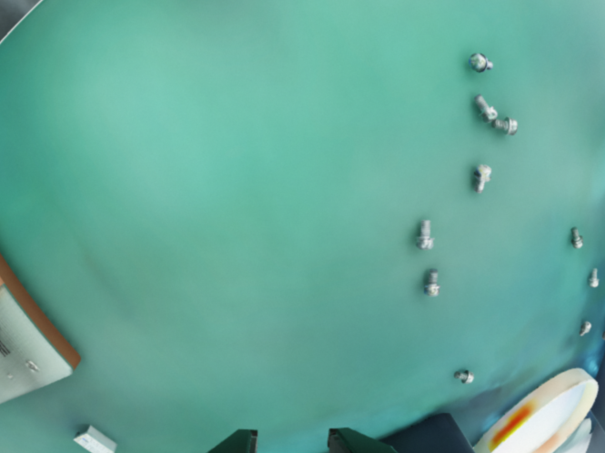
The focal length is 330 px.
how far ahead of the gripper tips is the white heat sink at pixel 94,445 along its axis
I need it in cm. Round it.
Answer:
5
For the TCP to reach the spot at pixel 312,335, what translation is needed in the TCP frame? I need it in cm. Round it.
Answer:
right by 1; up by 1; forward by 3
Move the end effector until it points at the white bowl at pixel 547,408 — how far in each direction, sideways and vertical? I need it in cm. Round it.
Answer:
right by 16; down by 7
